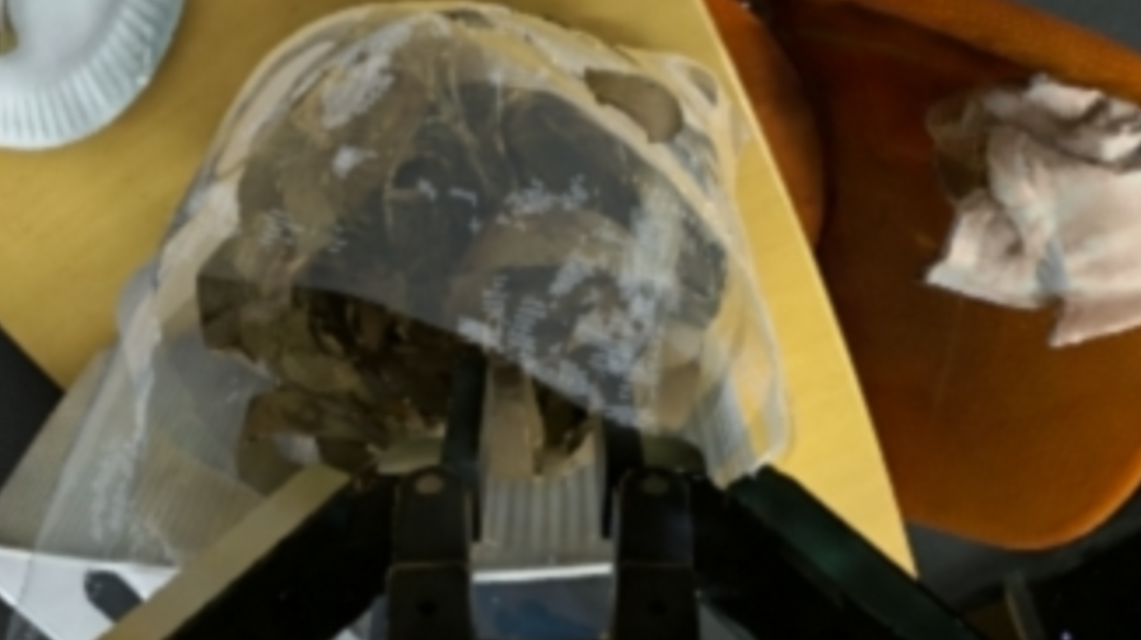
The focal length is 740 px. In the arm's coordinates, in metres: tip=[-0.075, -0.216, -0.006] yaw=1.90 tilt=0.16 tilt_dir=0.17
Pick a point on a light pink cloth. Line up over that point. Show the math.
Light pink cloth: pixel (1118, 225)
Where the gripper would land: (542, 332)
Offset right in the picture ≈ 0.290 m
Offset up in the picture ≈ -0.040 m, ignoring height (the point only appears above the landing spot because of the viewpoint)
Picture right, in the arm's axes = (cos(yaw), sin(yaw)) = (cos(1.90), sin(1.90)) = (-0.323, 0.946)
Picture up, in the arm's axes = (-sin(yaw), cos(yaw)) = (-0.946, -0.323)
Move = offset right × picture right + offset up × picture up = 0.290 × (-0.323, 0.946) + (-0.040) × (-0.946, -0.323) = (-0.056, 0.287) m
New position = tip + move = (-0.075, -0.216) + (-0.056, 0.287) = (-0.131, 0.071) m
Distance to move = √((-0.056)² + 0.287²) = 0.292 m
Lined up to begin with (within 0.02 m)? 0.292 ≥ 0.02, so no
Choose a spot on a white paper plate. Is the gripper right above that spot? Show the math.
White paper plate: pixel (61, 5)
Where the gripper would land: (542, 332)
Offset right in the picture ≈ -0.220 m
Offset up in the picture ≈ 0.054 m
Picture right, in the arm's axes = (cos(yaw), sin(yaw)) = (cos(1.90), sin(1.90)) = (-0.323, 0.946)
Picture up, in the arm's axes = (-sin(yaw), cos(yaw)) = (-0.946, -0.323)
Move = offset right × picture right + offset up × picture up = -0.220 × (-0.323, 0.946) + 0.054 × (-0.946, -0.323) = (0.020, -0.226) m
New position = tip + move = (-0.075, -0.216) + (0.020, -0.226) = (-0.055, -0.442) m
Distance to move = √(0.020² + (-0.226)²) = 0.227 m
Lined up (within 0.02 m)? 0.227 ≥ 0.02, so no
